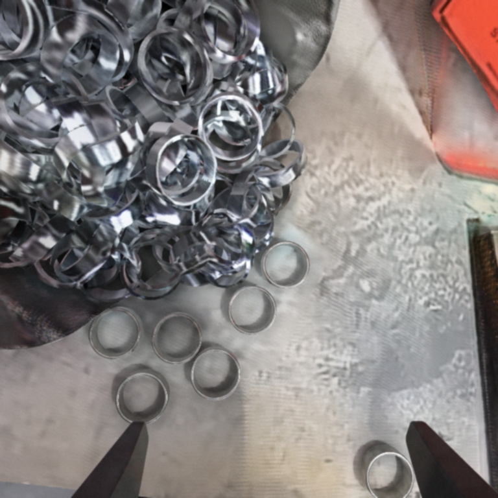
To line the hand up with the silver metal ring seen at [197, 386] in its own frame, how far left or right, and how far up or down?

49 mm to the left, then 105 mm down

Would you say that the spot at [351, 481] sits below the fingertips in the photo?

yes

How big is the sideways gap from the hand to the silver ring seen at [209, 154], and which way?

36 mm to the left

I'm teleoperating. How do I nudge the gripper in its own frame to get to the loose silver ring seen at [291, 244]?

25 mm to the right, then 16 mm down, then 173 mm forward

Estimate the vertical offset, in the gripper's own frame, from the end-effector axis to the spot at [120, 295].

40 mm down

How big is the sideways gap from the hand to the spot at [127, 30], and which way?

83 mm to the left

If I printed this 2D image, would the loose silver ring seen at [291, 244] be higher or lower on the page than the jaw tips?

higher

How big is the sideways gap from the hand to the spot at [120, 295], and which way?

105 mm to the left

